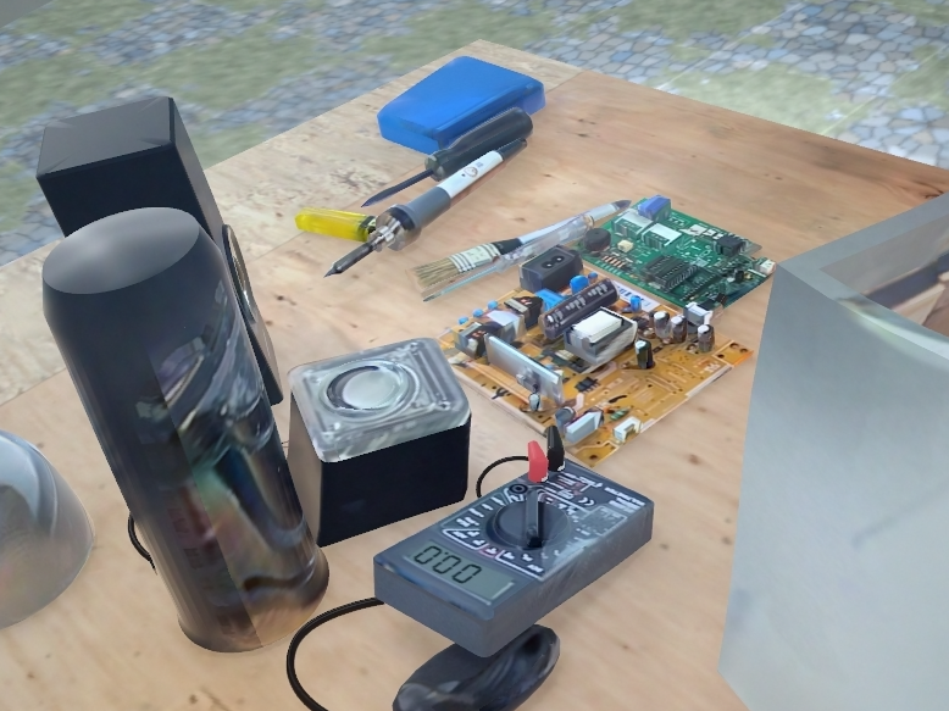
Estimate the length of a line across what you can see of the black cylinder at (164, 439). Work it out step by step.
Physical size ≈ 6.9 cm
Edges: (108, 464), (268, 396)
Apparent size = √((268 − 108)² + (464 − 396)²) = 174 px
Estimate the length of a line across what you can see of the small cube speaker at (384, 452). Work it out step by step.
Physical size ≈ 8.9 cm
Edges: (351, 352), (406, 518)
Apparent size = √((406 − 351)² + (518 − 352)²) = 175 px
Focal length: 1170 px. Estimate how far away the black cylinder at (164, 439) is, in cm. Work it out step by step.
Depth = focal length × physical size ÷ apparent size = 1170 × 6.9 ÷ 174 = 46.4 cm
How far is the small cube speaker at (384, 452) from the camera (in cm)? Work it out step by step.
Depth = focal length × physical size ÷ apparent size = 1170 × 8.9 ÷ 175 = 59.5 cm
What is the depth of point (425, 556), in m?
0.501
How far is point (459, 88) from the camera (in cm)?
95.0
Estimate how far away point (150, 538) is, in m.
0.495
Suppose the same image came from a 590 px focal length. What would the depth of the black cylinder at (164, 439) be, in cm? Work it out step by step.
Depth = focal length × physical size ÷ apparent size = 590 × 6.9 ÷ 174 = 23.4 cm
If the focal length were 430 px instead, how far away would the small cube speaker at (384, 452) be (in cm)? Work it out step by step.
Depth = focal length × physical size ÷ apparent size = 430 × 8.9 ÷ 175 = 21.9 cm
